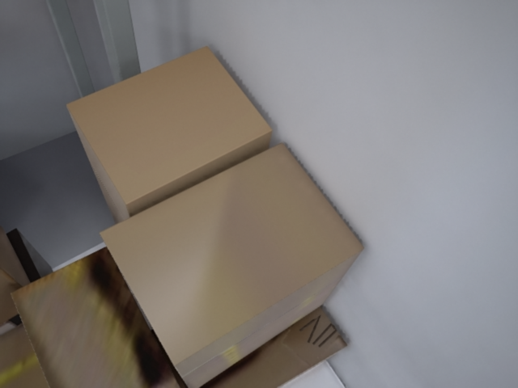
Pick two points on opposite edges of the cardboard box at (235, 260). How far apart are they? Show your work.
Actual size ≈ 29.4 cm
Opposite edges: (144, 312), (332, 207)
Size in the image = sqrt((332 - 144)^2 + (312 - 207)^2) = 215 px
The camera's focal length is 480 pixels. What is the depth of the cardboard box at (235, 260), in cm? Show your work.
Distance = focal length * actual size / size in the image = 480 * 29.4 / 215 = 65.6 cm
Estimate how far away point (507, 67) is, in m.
0.358
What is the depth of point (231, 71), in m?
0.792
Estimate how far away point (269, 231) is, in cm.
66.9
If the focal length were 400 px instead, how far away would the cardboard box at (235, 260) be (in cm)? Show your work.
Distance = focal length * actual size / size in the image = 400 * 29.4 / 215 = 54.7 cm
